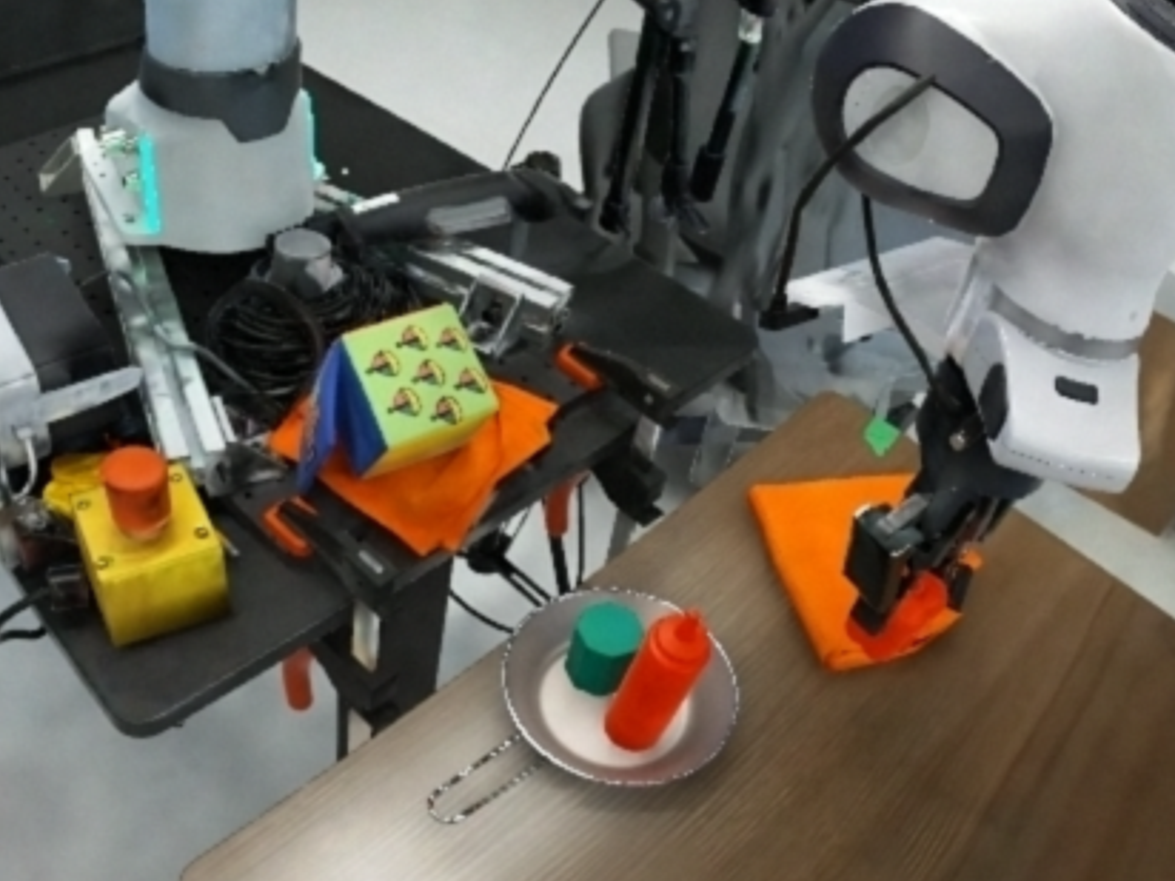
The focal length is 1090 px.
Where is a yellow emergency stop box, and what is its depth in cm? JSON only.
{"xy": [129, 517], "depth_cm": 57.5}
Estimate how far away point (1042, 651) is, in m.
0.65
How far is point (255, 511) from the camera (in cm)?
67.6
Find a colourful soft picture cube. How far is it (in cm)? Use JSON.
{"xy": [414, 380], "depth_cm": 64.1}
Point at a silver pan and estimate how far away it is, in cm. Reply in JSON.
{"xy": [551, 697], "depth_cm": 60.5}
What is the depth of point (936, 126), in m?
0.39
